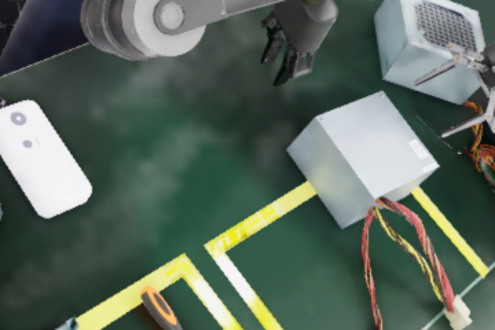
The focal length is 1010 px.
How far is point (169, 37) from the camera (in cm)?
92.3
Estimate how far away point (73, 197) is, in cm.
122.5
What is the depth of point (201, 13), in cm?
93.3
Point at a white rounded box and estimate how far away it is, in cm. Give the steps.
Position in the image: (51, 167)
Opposite edges: (6, 107), (70, 208)
Size in the image = √((70 − 6)² + (208 − 107)²) = 120 px
Actual size ≈ 15.3 cm
Distance from the camera = focal length × actual size ÷ size in the image = 1010 × 15.3 ÷ 120 = 128.8 cm
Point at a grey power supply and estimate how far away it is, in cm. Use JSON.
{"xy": [343, 173], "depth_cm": 139.4}
